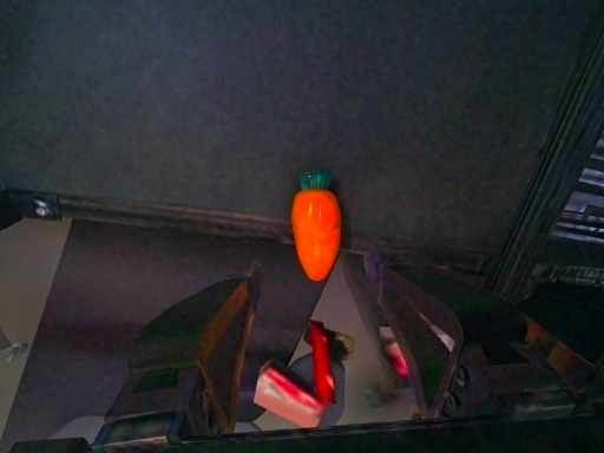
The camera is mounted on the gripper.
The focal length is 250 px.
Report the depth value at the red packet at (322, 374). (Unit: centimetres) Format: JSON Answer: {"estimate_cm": 46.9}
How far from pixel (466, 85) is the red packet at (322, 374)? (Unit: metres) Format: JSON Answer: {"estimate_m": 0.488}
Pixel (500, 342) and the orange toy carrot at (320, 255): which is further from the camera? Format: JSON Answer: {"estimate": "orange toy carrot at (320, 255)"}
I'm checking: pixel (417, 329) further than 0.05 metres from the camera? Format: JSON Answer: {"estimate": true}
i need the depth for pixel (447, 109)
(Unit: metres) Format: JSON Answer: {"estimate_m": 0.186}
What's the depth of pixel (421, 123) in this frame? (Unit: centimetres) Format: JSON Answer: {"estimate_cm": 18.9}
